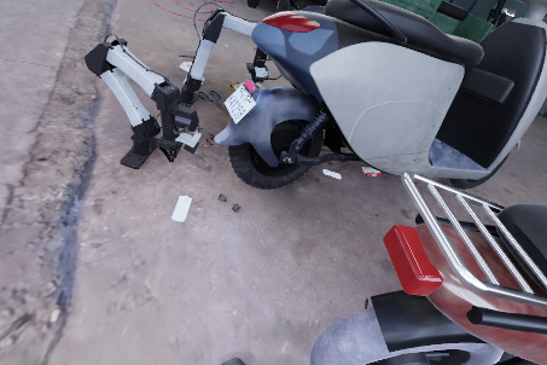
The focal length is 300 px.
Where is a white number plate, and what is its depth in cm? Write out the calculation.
Pixel: (245, 102)
Edges: (230, 113), (249, 94)
Size in the image = √((249 - 230)² + (113 - 94)²) = 27 px
True size ≈ 8.9 cm
Distance from the camera = focal length × true size / size in the image = 300 × 8.9 / 27 = 98.9 cm
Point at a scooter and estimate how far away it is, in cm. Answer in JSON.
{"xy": [356, 76], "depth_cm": 92.2}
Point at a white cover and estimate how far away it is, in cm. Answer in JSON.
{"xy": [180, 206], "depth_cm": 103.9}
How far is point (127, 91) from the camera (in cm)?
103.5
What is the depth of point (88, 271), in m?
0.818
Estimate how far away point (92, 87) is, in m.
1.443
